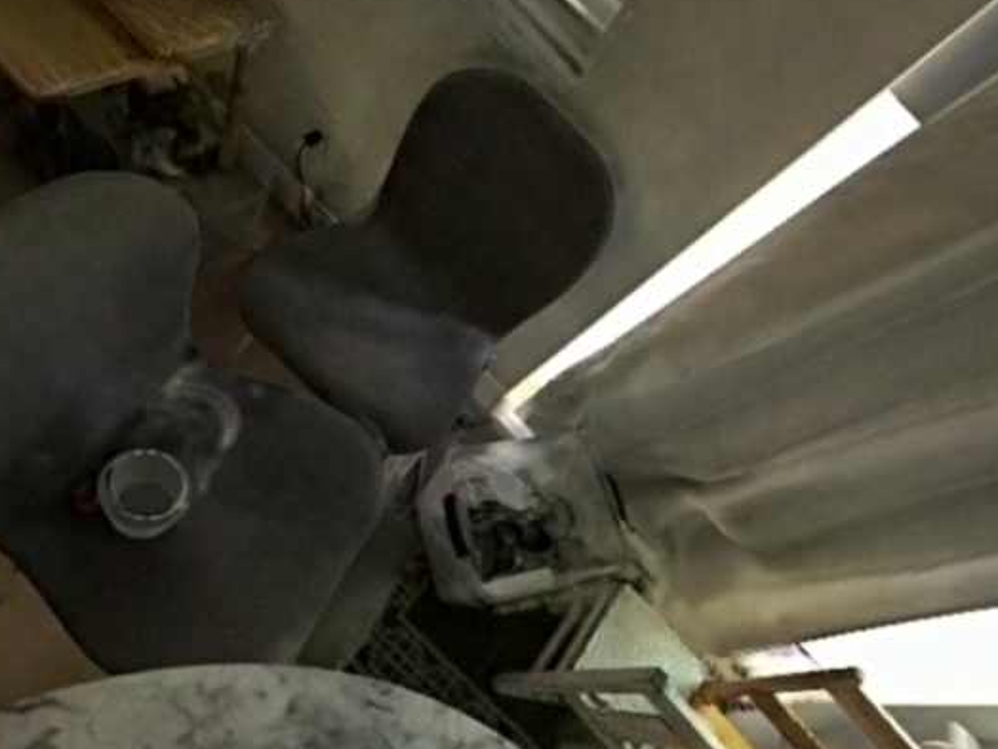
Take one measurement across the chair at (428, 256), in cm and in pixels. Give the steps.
Real size ≈ 61.8 cm
Edges: (312, 390), (556, 110)
Size in the image = √((556 − 312)² + (390 − 110)²) = 371 px
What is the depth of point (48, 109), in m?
1.044
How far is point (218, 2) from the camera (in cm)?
121.3
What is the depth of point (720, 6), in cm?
85.9
